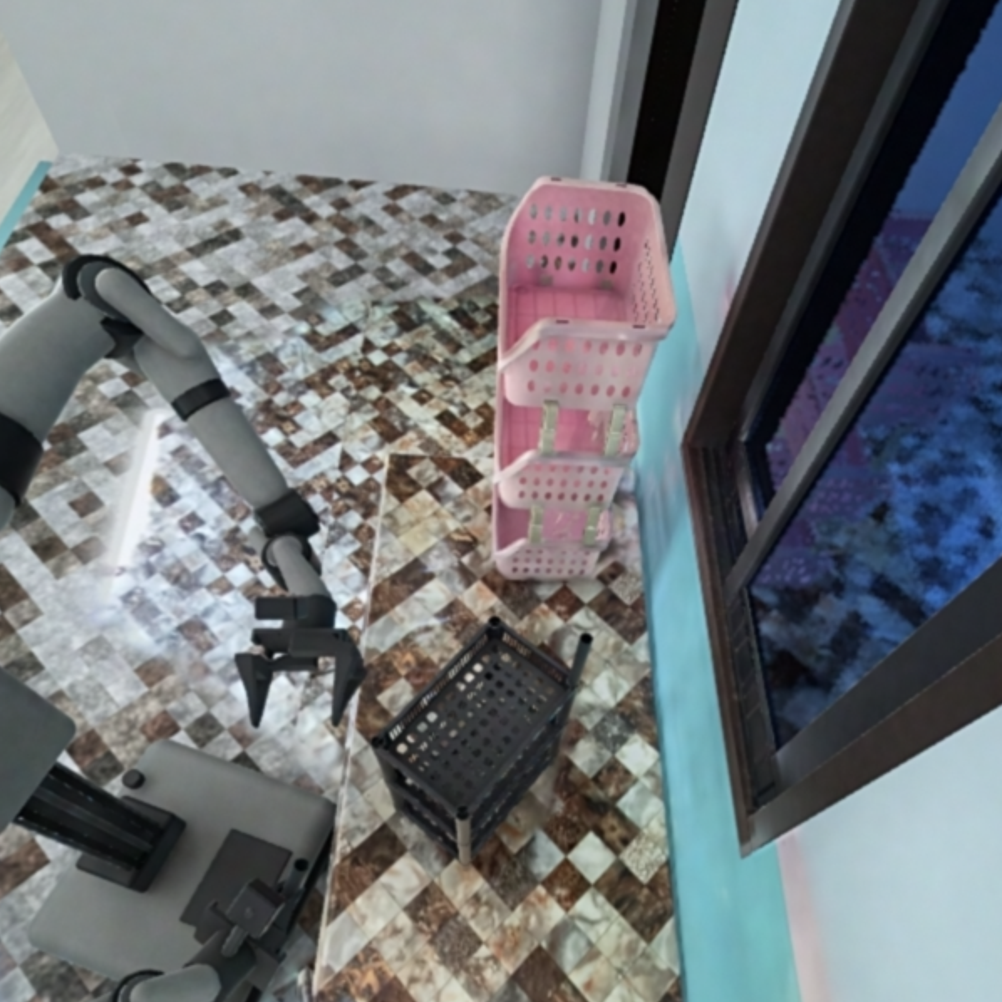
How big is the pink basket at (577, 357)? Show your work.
Actual size ≈ 36.2 cm
Edge pixels: (583, 408), (592, 181)
Size in pixels = √((592 - 583)² + (408 - 181)²) = 227 px
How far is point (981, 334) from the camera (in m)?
0.544
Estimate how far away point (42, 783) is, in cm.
109.4
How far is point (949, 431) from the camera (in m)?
0.579
